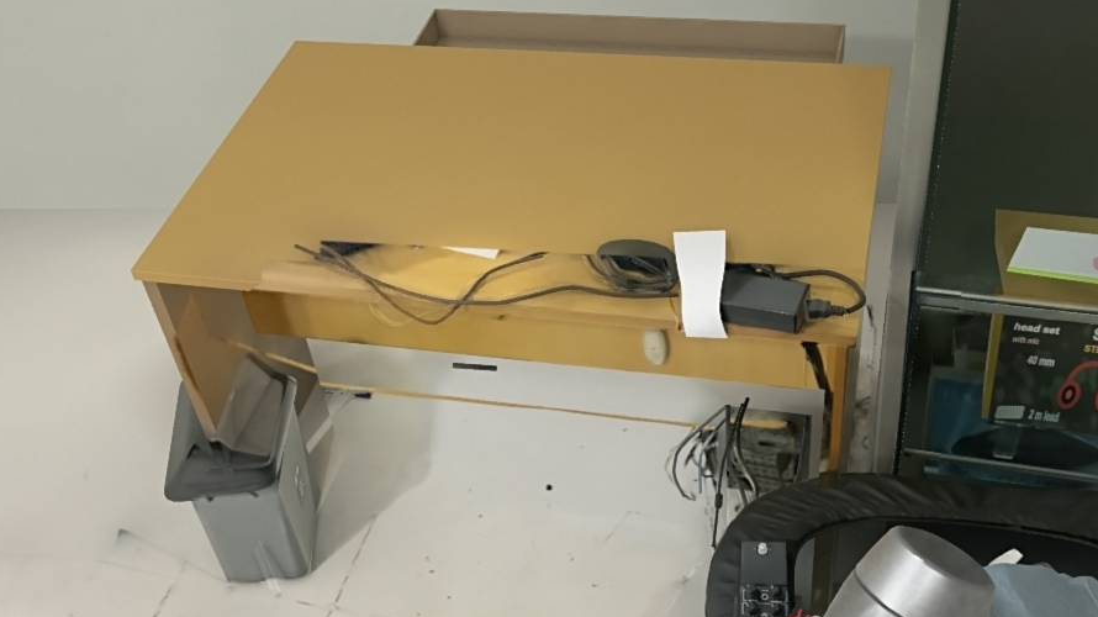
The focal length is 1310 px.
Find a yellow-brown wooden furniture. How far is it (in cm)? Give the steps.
Pixel: (552, 347)
Endpoints: (246, 310), (804, 366)
Apparent size = sqrt((804 - 246)**2 + (366 - 310)**2) = 561 px
Actual size ~ 77.3 cm
Distance = focal length * actual size / apparent size = 1310 * 77.3 / 561 = 180.5 cm
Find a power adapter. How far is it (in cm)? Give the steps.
Pixel: (774, 293)
Endpoints: (720, 292), (831, 317)
Apparent size = sqrt((831 - 720)**2 + (317 - 292)**2) = 114 px
Actual size ~ 13.8 cm
Distance = focal length * actual size / apparent size = 1310 * 13.8 / 114 = 158.6 cm
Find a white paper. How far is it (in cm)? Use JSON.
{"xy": [700, 272], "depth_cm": 165.4}
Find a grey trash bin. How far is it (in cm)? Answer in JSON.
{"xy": [232, 526], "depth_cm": 221.9}
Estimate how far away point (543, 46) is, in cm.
232.9
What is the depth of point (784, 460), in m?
2.242
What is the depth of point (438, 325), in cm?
177.1
